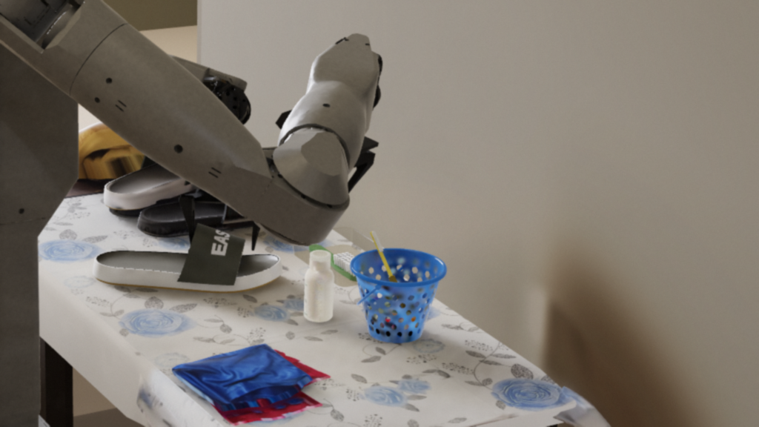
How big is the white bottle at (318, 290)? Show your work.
Actual span ≈ 7.8 cm
Opposite edges: (318, 322), (319, 271)
Span in the image = √((319 − 318)² + (322 − 271)²) = 51 px
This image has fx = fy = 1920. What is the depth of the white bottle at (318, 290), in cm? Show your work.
Depth = focal length × actual span / span in the image = 1920 × 7.8 / 51 = 293.6 cm
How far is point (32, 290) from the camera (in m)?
2.625
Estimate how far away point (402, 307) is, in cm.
281.1
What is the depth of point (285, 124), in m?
2.466
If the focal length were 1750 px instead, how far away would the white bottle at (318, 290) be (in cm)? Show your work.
Depth = focal length × actual span / span in the image = 1750 × 7.8 / 51 = 267.6 cm
